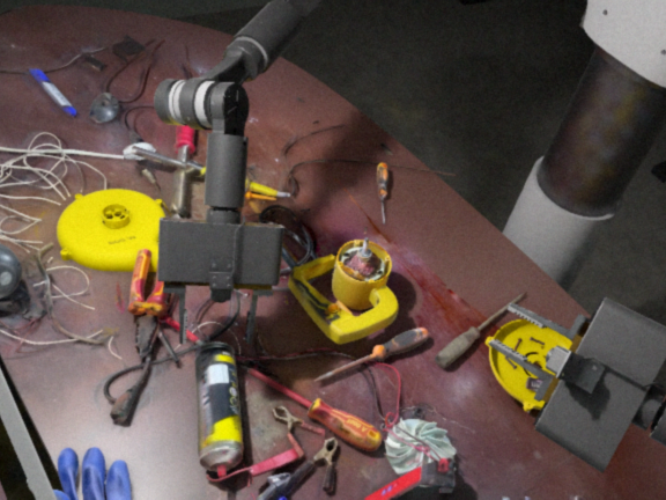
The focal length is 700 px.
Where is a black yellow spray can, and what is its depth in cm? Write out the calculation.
Position in the image: (215, 443)
Opposite edges: (196, 411), (240, 409)
Size in the image = sqrt((240 - 196)^2 + (411 - 409)^2) = 44 px
Physical size: about 5.3 cm
Distance = focal length * physical size / size in the image = 700 * 5.3 / 44 = 84.3 cm
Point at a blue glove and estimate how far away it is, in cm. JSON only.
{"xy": [117, 487], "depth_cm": 81.6}
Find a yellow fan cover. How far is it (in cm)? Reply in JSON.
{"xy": [111, 251], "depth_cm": 102.5}
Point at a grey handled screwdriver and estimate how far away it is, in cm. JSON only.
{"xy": [445, 360], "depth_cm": 105.0}
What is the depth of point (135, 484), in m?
0.85
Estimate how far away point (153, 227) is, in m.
1.07
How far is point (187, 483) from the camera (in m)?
0.86
